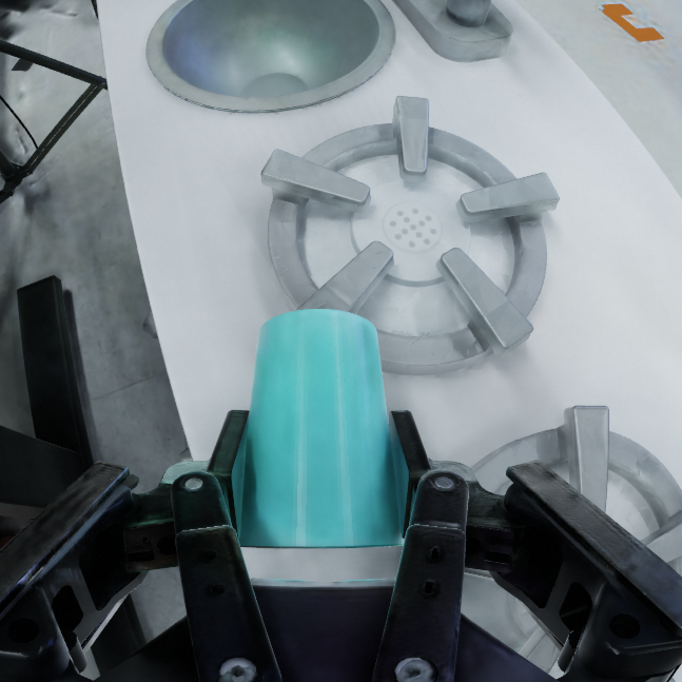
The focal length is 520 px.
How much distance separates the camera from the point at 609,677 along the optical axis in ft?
0.230

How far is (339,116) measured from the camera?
0.887ft

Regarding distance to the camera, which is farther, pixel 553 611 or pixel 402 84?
pixel 402 84

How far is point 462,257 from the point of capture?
0.213 metres

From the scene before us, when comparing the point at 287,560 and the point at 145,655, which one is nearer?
the point at 145,655

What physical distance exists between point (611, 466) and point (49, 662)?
8.38 inches

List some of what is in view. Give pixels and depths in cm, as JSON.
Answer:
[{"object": "teal cup", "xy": [336, 490], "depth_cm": 13.0}, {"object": "toy sink bowl", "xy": [320, 50], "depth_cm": 35.5}]

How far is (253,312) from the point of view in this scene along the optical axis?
0.228 meters

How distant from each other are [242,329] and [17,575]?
6.19 inches

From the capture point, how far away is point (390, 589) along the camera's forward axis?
0.296 feet

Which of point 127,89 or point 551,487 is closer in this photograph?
point 551,487

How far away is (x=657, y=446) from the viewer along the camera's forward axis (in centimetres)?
21.2

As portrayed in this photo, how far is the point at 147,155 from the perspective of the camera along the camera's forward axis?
0.258m

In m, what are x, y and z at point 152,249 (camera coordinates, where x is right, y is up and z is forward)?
(-0.090, 0.043, 0.238)

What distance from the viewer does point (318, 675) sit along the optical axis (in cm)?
7.1

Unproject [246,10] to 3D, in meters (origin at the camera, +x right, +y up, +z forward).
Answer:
(-0.071, 0.252, 0.340)

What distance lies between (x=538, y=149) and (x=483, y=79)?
0.060m

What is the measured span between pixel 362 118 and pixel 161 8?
18.5 cm
